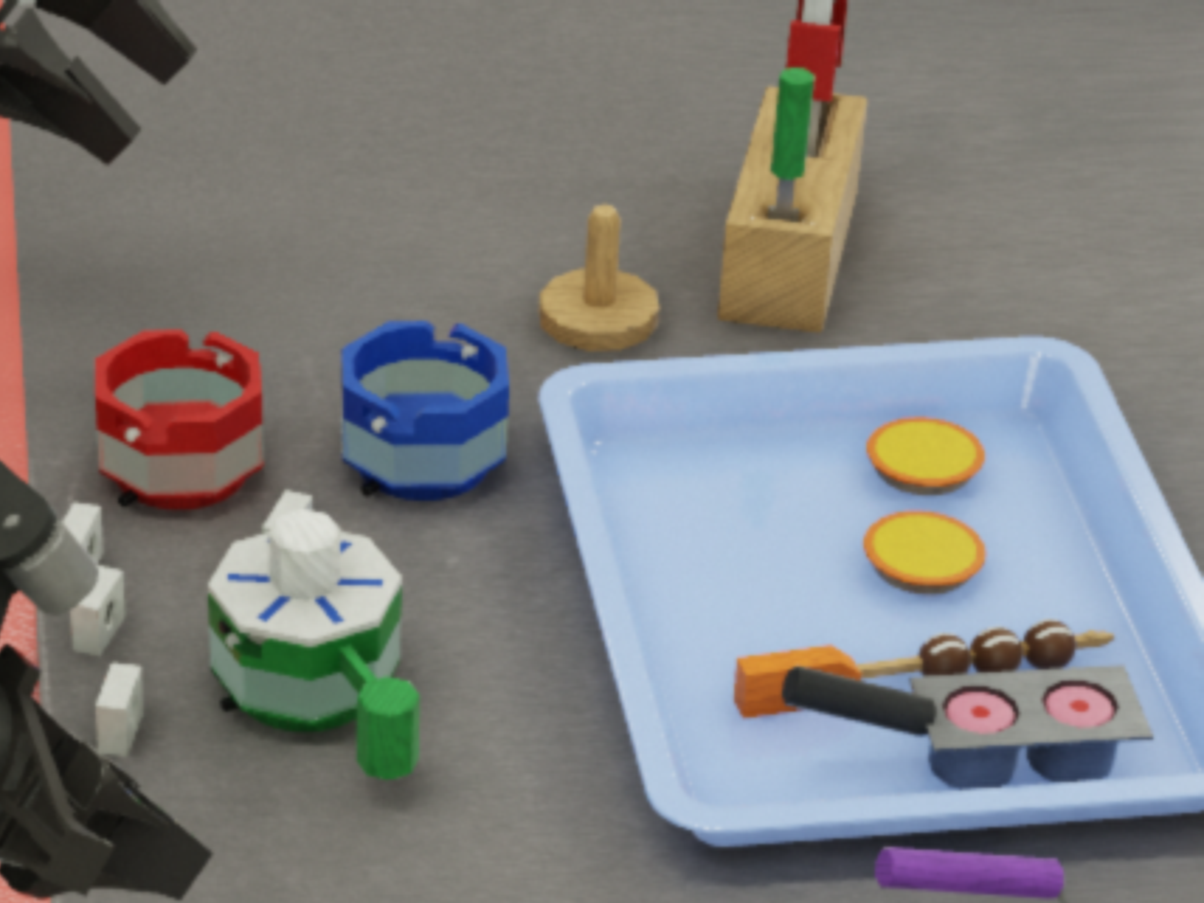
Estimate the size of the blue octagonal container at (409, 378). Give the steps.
Actual size ≈ 8.7 cm
Edges: (424, 320), (424, 500)
Apparent size = 500 − 320 = 180 px
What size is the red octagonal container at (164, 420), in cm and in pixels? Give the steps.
Actual size ≈ 8.7 cm
Edges: (180, 329), (180, 509)
Apparent size = 509 − 329 = 180 px
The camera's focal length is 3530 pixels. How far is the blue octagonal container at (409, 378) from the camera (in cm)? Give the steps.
Distance from the camera = focal length × actual size ÷ apparent size = 3530 × 8.7 ÷ 180 = 170.6 cm
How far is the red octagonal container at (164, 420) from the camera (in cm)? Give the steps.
Distance from the camera = focal length × actual size ÷ apparent size = 3530 × 8.7 ÷ 180 = 170.6 cm
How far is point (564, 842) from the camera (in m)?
1.46
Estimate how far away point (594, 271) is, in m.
1.72
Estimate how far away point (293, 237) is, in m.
1.81
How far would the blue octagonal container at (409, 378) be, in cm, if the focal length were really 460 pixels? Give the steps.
Distance from the camera = focal length × actual size ÷ apparent size = 460 × 8.7 ÷ 180 = 22.2 cm
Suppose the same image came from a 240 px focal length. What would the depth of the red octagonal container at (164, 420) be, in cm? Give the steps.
Distance from the camera = focal length × actual size ÷ apparent size = 240 × 8.7 ÷ 180 = 11.6 cm
